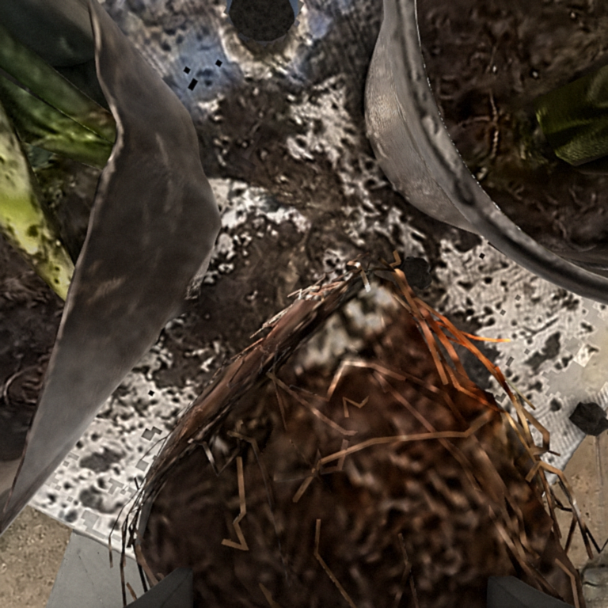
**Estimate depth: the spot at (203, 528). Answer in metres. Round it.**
0.14 meters

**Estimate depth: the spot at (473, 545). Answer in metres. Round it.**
0.12 meters

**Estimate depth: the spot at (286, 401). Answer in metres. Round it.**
0.13 meters

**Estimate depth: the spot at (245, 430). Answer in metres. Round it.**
0.13 meters

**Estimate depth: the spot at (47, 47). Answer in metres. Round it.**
0.24 meters

